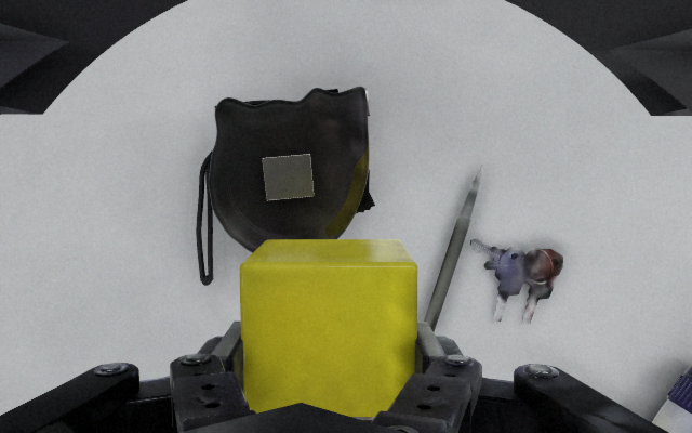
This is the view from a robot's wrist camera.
What is the true 3D distance from the tape measure at column 324, row 152 to point column 141, row 411? Roughly is fine.
About 14 cm.

Depth of point column 295, row 104 from the viewer? Roughly is fine.
About 24 cm.

the tape measure at column 324, row 152 further than 13 cm from cam
Yes.

Along the viewing direction, how far away is point column 105, row 300? Roughly is fine.
About 29 cm.

distance from camera to point column 174, row 265? Roughly is fine.
About 29 cm.

I need the actual distance from point column 13, row 309 to point column 295, row 104, not the on-screen one. Roughly is fine.
About 19 cm.

